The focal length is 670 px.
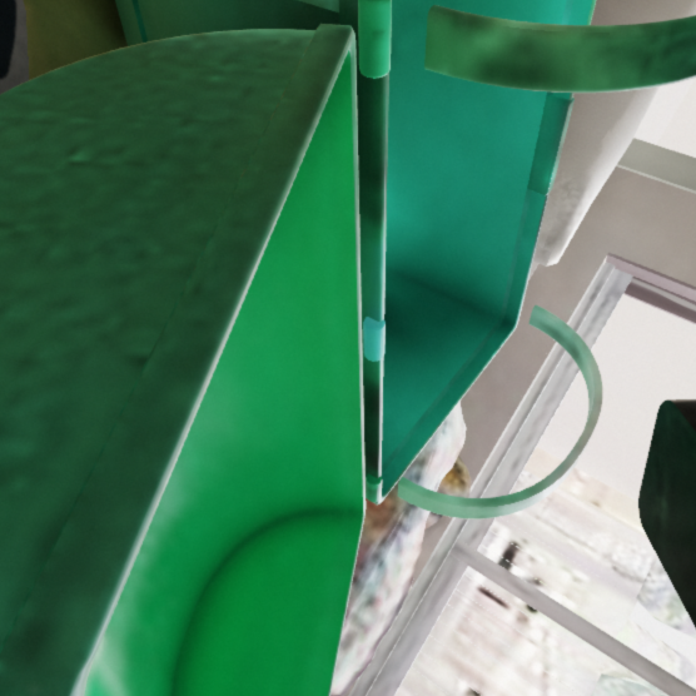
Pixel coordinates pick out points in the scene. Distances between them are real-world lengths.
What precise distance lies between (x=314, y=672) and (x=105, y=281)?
0.123m

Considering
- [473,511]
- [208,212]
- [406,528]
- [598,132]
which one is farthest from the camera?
[598,132]

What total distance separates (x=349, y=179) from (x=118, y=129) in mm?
37

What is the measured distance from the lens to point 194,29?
11.1 centimetres

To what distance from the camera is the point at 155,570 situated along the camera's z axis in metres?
0.131

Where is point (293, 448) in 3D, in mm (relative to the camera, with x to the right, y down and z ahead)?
(-12, 22, 149)

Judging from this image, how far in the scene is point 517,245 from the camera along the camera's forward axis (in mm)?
198

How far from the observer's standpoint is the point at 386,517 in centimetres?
115.8

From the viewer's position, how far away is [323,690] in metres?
0.145

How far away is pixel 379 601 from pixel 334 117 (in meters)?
1.180

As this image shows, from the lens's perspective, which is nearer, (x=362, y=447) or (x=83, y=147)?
(x=83, y=147)

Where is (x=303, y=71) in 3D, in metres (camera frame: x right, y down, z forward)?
(-0.005, -0.030, 0.071)

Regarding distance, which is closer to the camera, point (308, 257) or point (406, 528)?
point (308, 257)

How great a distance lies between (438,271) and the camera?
0.224m

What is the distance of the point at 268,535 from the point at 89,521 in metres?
0.136

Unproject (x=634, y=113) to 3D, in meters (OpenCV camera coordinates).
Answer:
(0.653, -0.535, 1.491)

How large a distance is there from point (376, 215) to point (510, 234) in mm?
100

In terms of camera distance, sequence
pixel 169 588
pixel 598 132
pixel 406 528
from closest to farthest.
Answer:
pixel 169 588, pixel 406 528, pixel 598 132

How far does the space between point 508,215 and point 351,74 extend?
11.9 centimetres

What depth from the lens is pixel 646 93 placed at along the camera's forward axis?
1.508 meters

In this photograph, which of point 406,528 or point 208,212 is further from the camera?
point 406,528

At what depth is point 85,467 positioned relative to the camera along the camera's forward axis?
4.1cm

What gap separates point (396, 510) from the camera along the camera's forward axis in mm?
1172
